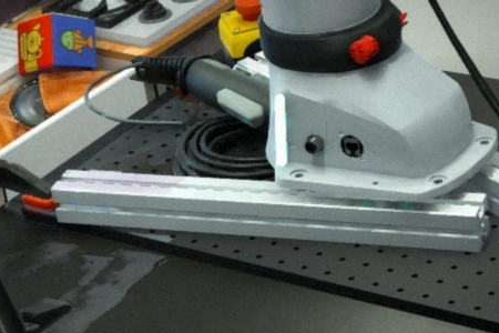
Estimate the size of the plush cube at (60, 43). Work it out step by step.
True size ≈ 11.0 cm
Edges: (17, 45), (95, 43)
Size in the image = sqrt((95 - 17)^2 + (45 - 43)^2) = 78 px
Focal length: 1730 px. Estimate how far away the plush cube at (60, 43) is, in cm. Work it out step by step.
Distance = focal length * true size / size in the image = 1730 * 11.0 / 78 = 244.0 cm
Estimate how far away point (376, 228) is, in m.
1.602
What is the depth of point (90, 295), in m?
1.632
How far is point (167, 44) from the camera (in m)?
2.453
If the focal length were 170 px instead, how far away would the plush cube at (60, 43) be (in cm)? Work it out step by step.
Distance = focal length * true size / size in the image = 170 * 11.0 / 78 = 24.0 cm
